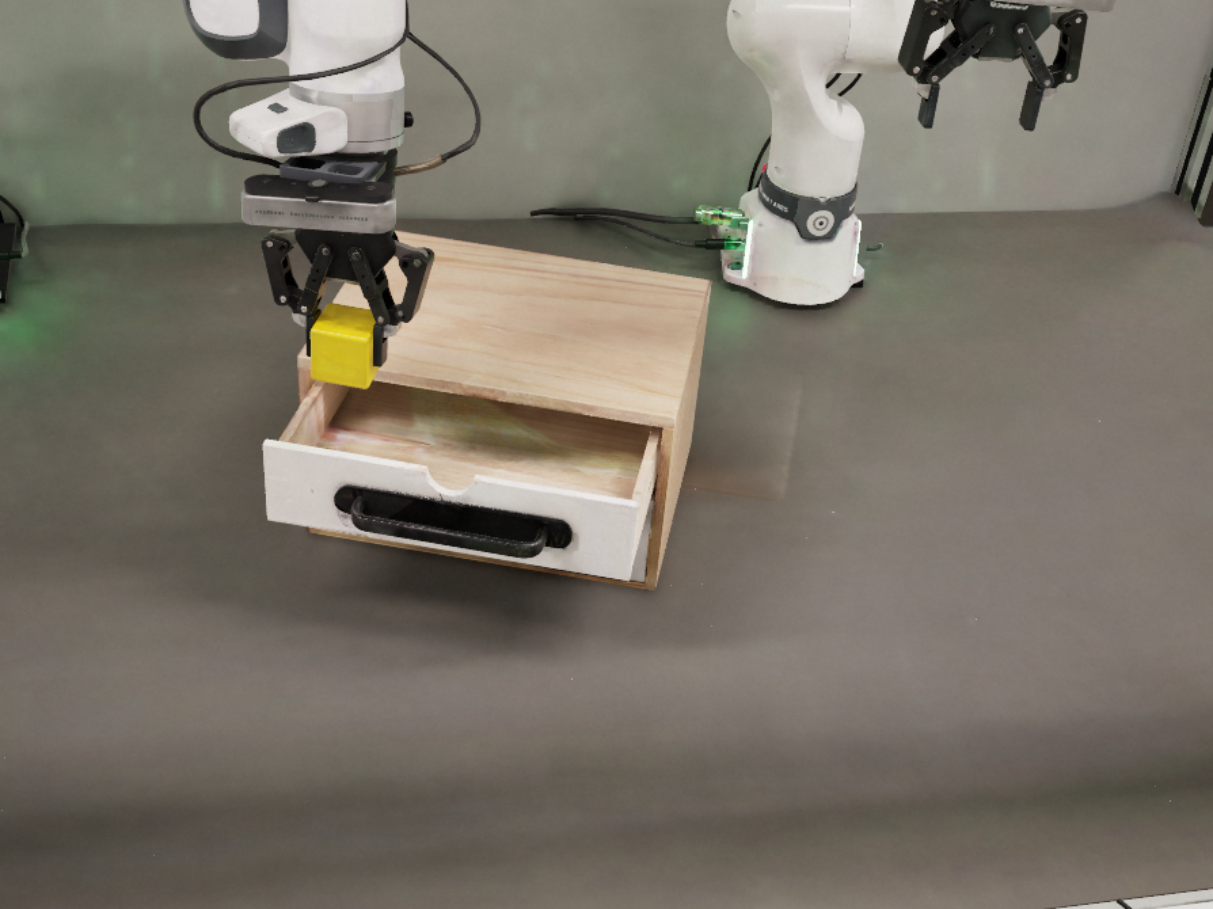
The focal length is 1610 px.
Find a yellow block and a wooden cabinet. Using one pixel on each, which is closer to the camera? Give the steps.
Yellow block: pixel (342, 330), depth ≈ 134.0 cm
Wooden cabinet: pixel (518, 437), depth ≈ 153.9 cm
Compare the depths: 134.0 < 153.9
Closer: yellow block
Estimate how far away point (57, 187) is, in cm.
198.6
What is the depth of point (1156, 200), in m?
2.370
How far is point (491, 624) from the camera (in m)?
1.506
